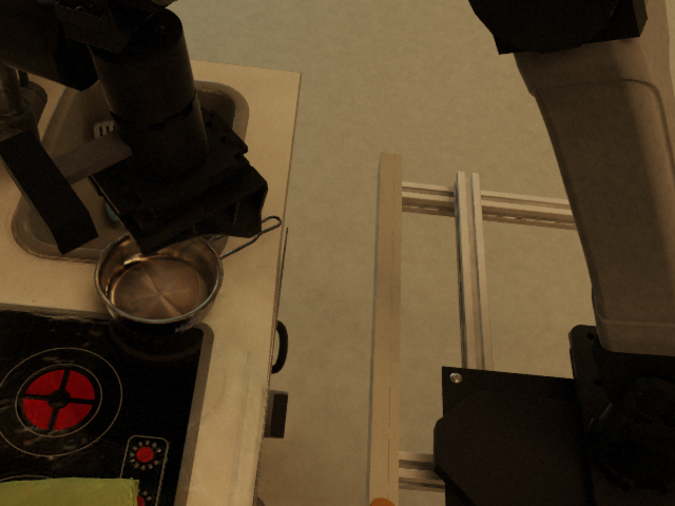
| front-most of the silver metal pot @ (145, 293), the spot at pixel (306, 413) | the silver metal pot @ (145, 293) |
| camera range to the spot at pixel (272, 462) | 1.37m |
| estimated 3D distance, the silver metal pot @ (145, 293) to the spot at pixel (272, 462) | 0.72m |
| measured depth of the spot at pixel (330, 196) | 1.74m |
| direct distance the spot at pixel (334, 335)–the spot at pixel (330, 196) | 0.33m |
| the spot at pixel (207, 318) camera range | 0.71m |
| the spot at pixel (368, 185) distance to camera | 1.78m |
